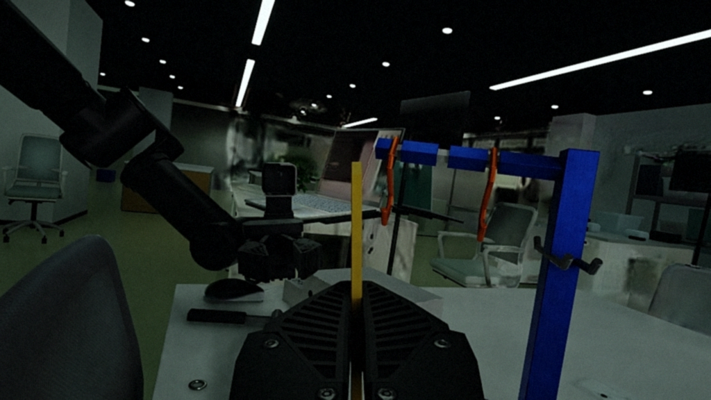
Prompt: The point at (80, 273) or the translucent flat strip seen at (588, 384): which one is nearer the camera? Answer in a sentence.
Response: Depth-wise, of the point at (80, 273) and the translucent flat strip seen at (588, 384), the nearer is the point at (80, 273).

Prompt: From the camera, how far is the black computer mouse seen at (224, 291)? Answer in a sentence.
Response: The range from the camera to the black computer mouse seen at (224, 291) is 704mm.

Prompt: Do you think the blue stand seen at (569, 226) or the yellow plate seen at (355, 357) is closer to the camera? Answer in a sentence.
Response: Between the blue stand seen at (569, 226) and the yellow plate seen at (355, 357), the one closer to the camera is the yellow plate.

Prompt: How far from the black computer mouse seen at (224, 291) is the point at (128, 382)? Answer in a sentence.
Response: Going straight from the point at (128, 382) to the black computer mouse seen at (224, 291) covers 250mm.

